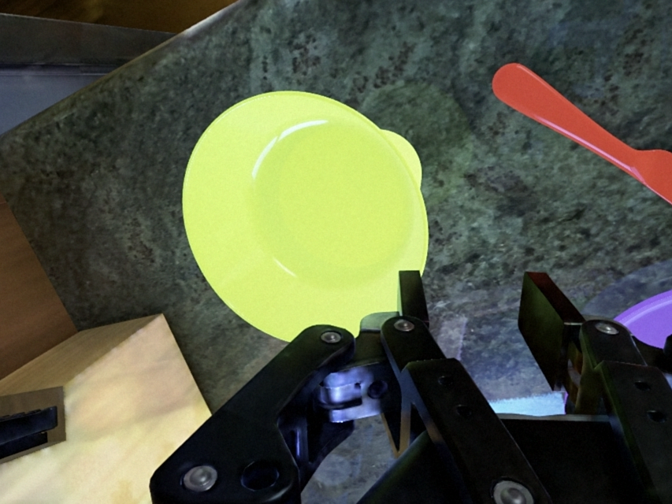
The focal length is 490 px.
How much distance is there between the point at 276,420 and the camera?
0.303 ft

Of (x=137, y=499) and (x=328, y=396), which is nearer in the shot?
(x=328, y=396)

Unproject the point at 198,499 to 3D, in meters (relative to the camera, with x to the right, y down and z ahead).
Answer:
(-0.021, 0.037, 0.075)

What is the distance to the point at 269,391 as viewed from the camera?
0.327 ft

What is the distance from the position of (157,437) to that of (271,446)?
36.4 cm

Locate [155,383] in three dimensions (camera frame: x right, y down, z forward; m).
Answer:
(-0.150, 0.110, 0.416)

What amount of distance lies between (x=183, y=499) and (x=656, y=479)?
0.232ft

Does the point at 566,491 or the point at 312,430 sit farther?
the point at 312,430

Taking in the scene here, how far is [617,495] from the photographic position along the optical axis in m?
0.076

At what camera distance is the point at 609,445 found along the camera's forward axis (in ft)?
0.284

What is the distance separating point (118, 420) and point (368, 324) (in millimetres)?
313

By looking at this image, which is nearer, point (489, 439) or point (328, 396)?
point (489, 439)

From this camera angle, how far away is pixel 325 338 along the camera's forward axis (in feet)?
0.391

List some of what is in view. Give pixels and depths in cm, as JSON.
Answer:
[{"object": "red-orange knife", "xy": [658, 166], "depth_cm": 28.3}]

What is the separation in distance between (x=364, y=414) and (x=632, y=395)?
6.0 centimetres

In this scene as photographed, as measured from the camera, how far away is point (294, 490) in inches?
3.04

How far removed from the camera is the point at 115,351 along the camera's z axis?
1.276ft

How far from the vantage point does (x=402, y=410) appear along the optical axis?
0.106 metres
